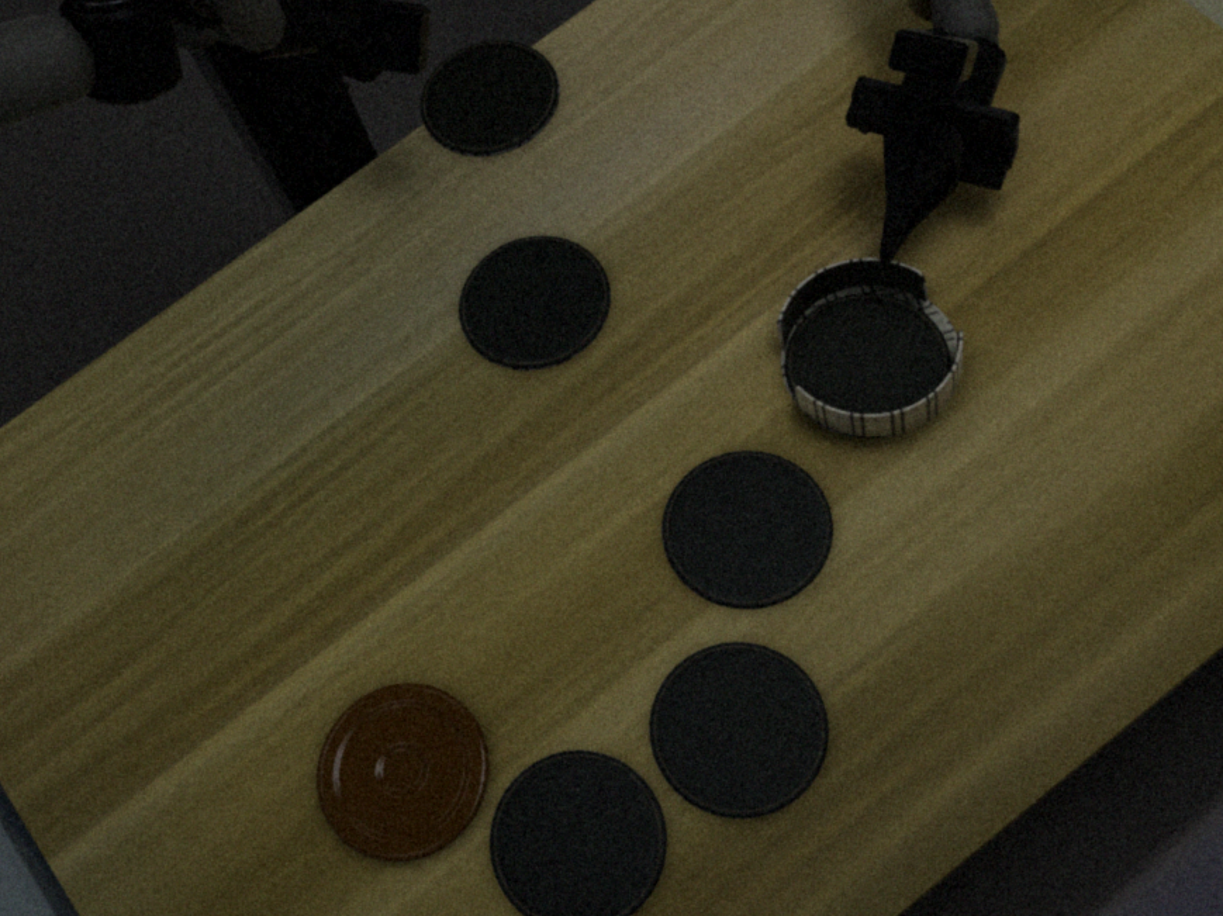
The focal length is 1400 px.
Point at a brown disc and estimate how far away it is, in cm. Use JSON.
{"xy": [422, 756], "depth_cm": 84.7}
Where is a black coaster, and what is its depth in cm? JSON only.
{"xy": [496, 120], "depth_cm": 104.3}
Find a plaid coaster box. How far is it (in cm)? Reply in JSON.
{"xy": [853, 277], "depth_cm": 91.9}
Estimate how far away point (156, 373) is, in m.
1.006
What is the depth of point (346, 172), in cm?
141.3
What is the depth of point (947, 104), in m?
0.859
